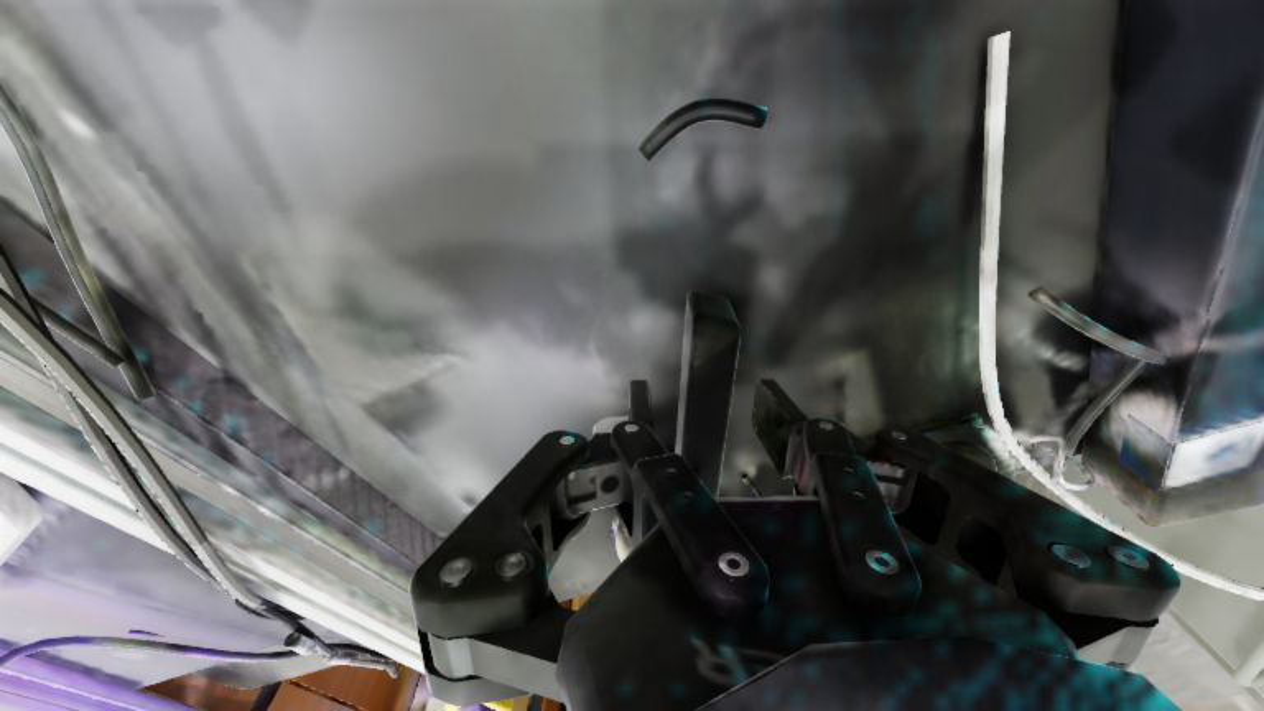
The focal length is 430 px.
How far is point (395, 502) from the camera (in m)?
0.226
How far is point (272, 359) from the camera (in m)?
0.172
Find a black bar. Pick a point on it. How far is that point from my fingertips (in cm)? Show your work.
Where the fingertips would meet: at (700, 400), depth ≈ 17.4 cm
Black bar: at (700, 415), depth ≈ 16.3 cm
Forward = object depth - fingertip depth = 16.3 - 17.4 = -1.1 cm
Right of the fingertips ≈ -0.1 cm
Down from the fingertips ≈ 0.5 cm
Total distance = √(forward² + right² + down²) = √((-1.1)² + (-0.1)² + 0.5²) = 1.2 cm
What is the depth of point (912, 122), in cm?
13.0
